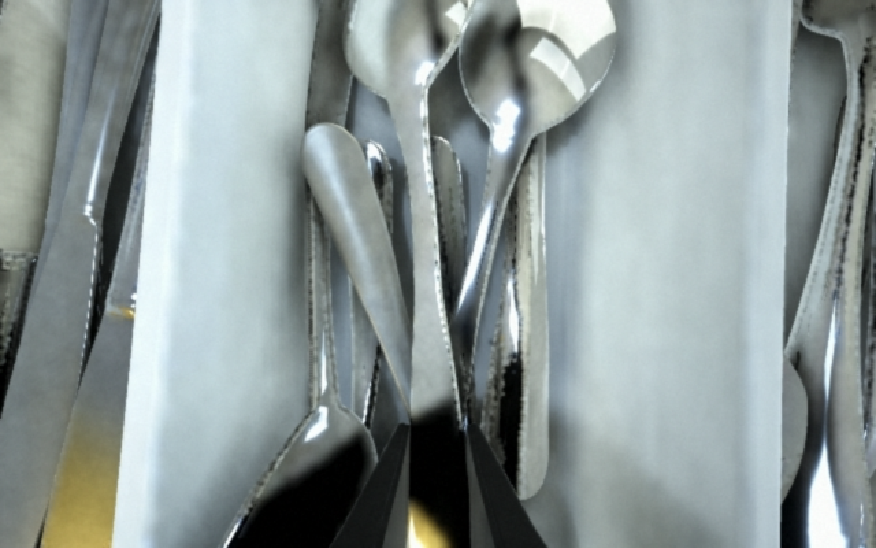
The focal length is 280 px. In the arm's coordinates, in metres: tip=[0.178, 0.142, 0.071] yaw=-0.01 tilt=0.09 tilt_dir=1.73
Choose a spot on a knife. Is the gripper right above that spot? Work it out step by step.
Knife: at (77, 91)
Spot straight below the gripper: (441, 432)
Error right in the picture ≈ -0.098 m
Error up in the picture ≈ 0.092 m
Picture right, in the arm's axes = (cos(yaw), sin(yaw)) = (cos(-0.01), sin(-0.01)) = (1.000, -0.010)
Picture up, in the arm's axes = (-sin(yaw), cos(yaw)) = (0.010, 1.000)
Move = error right × picture right + error up × picture up = -0.098 × (1.000, -0.010) + 0.092 × (0.010, 1.000) = (-0.097, 0.093) m
Goal = tip + move = (0.178, 0.142) + (-0.097, 0.093) = (0.081, 0.235) m
Distance to move = √((-0.097)² + 0.093²) = 0.134 m
Lined up (within 0.02 m)? 0.134 ≥ 0.02, so no
